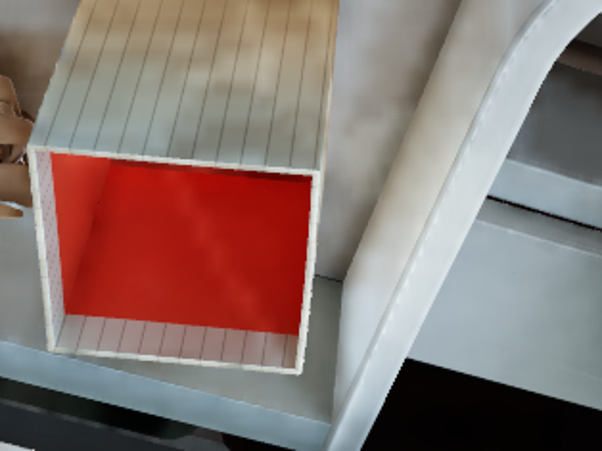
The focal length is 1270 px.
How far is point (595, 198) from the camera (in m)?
0.480
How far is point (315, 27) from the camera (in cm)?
34.8
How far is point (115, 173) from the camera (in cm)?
40.9
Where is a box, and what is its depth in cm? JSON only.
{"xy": [231, 71], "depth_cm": 33.0}
